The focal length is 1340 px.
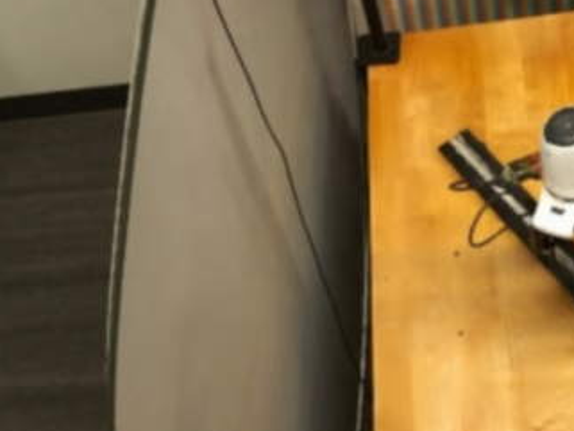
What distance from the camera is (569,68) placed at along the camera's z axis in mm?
2559

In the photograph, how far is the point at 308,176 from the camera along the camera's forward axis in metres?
2.634

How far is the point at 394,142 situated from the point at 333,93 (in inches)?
15.95

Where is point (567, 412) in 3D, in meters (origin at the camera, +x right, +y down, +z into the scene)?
(0.457, 0.320, 2.191)

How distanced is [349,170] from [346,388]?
1.653ft

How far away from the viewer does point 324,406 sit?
2.699 meters

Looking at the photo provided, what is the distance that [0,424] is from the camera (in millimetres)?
3256

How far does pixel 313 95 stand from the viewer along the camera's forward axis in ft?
8.909

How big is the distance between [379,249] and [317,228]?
0.290 meters

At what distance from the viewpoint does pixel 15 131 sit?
375.6 cm

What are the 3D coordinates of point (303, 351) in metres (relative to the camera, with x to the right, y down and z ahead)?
(0.030, 0.256, 2.523)

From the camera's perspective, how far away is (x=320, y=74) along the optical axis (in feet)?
9.175

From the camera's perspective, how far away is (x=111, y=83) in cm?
363.1

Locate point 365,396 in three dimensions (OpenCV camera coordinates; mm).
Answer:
(182, 417, 3093)

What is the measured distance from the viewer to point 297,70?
2.575 m

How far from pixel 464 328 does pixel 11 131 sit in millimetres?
1854

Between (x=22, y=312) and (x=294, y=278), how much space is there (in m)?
1.183
